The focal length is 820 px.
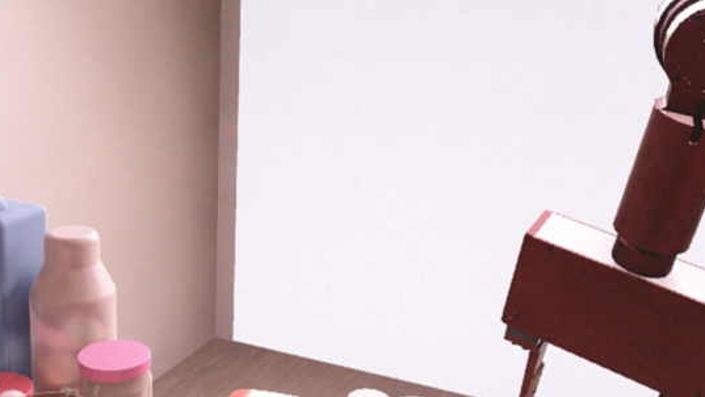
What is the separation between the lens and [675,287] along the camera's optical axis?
510mm

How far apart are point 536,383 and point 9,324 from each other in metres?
0.75

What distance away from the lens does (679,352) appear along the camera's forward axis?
518 millimetres

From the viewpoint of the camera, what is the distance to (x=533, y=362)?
1.927 feet

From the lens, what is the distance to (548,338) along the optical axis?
1.846 feet

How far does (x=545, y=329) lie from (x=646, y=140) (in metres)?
0.15

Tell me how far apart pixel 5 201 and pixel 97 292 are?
0.19m

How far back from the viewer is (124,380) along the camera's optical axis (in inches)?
37.73

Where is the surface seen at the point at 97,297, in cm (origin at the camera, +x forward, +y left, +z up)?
(104.8, 32.8, -12.8)

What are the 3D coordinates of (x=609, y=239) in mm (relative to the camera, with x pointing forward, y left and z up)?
(549, -170, -27)

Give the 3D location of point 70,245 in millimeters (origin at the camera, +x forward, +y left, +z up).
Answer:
(1028, 357, -59)

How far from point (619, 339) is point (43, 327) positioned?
2.492ft

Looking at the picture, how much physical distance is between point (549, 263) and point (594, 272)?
2.9 centimetres

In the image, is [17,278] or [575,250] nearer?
[575,250]

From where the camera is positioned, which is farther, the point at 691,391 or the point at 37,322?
the point at 37,322

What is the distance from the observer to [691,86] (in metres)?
0.47

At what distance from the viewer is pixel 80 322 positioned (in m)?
1.04

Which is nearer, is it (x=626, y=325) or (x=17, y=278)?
(x=626, y=325)

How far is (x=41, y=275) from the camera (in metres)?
1.04

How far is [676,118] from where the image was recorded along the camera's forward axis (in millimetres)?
467

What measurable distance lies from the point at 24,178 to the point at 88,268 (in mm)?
1305
